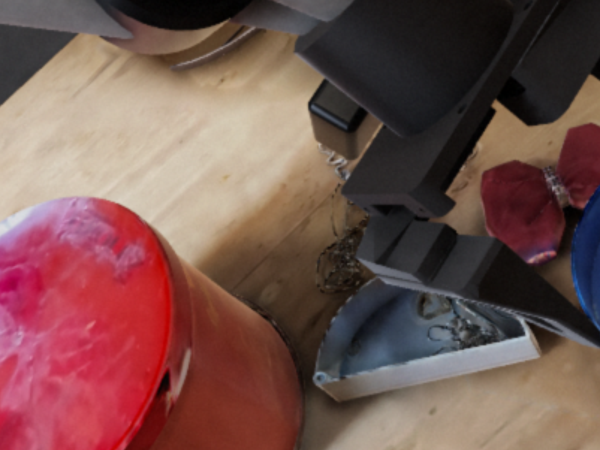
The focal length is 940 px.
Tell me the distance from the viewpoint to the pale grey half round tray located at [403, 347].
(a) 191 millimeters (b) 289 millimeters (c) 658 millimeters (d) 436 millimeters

d

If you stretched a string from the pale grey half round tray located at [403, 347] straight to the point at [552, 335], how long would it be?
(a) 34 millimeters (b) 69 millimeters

b

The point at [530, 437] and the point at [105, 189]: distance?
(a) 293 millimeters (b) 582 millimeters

a

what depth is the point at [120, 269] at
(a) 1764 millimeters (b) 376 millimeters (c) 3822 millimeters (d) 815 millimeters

b

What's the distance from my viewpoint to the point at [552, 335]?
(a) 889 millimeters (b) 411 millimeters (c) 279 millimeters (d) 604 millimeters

b

